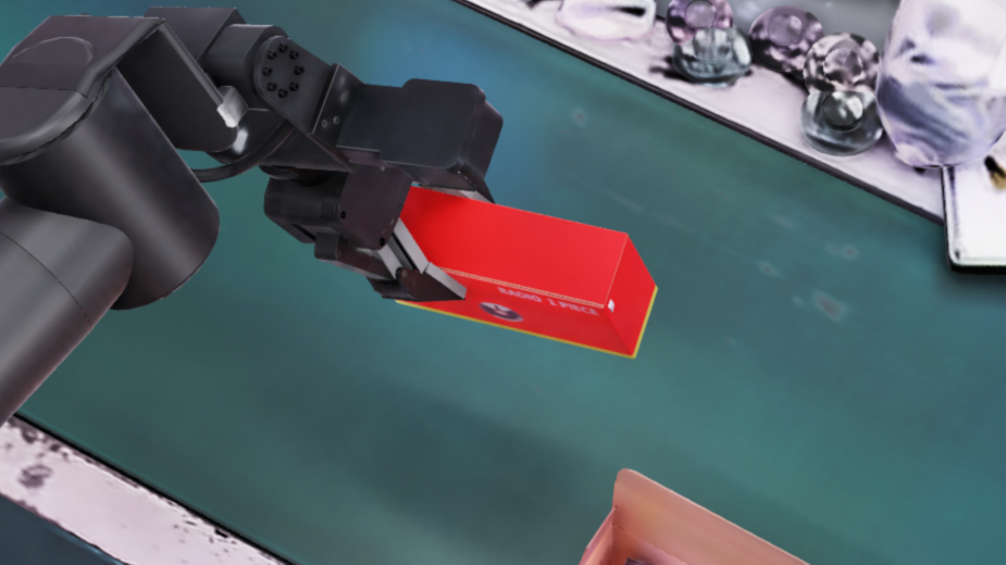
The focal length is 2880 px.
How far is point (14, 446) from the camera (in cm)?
175.0
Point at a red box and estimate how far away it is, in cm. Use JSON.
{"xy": [498, 255], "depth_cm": 155.5}
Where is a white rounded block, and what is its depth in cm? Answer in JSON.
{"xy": [616, 16], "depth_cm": 190.0}
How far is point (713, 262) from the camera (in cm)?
180.9
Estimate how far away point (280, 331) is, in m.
1.794
